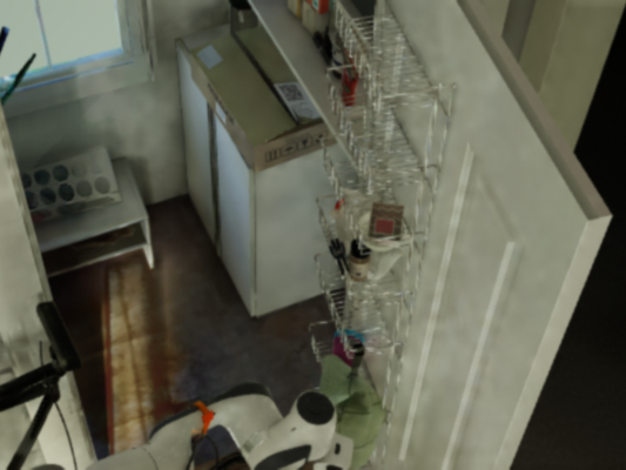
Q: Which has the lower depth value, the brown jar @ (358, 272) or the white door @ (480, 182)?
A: The white door
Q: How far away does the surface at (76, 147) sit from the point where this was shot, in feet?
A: 11.9ft
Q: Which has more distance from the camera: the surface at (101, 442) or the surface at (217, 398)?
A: The surface at (101, 442)
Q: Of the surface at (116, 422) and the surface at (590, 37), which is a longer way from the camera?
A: The surface at (116, 422)
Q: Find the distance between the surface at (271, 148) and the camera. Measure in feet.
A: 9.9ft
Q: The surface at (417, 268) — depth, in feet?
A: 6.8ft
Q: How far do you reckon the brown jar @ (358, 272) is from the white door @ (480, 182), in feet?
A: 1.9ft
